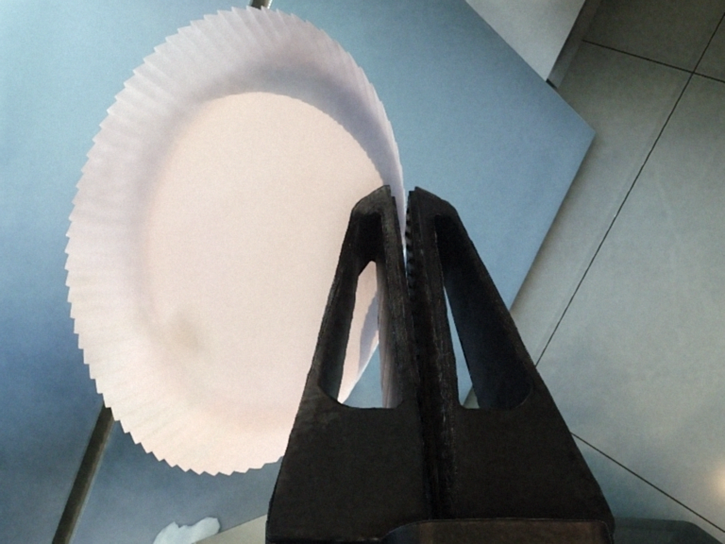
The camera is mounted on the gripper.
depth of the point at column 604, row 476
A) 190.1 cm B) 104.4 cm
B
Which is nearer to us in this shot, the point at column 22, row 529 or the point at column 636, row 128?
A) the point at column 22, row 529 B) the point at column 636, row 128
A
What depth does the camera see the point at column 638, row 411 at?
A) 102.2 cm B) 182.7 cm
A
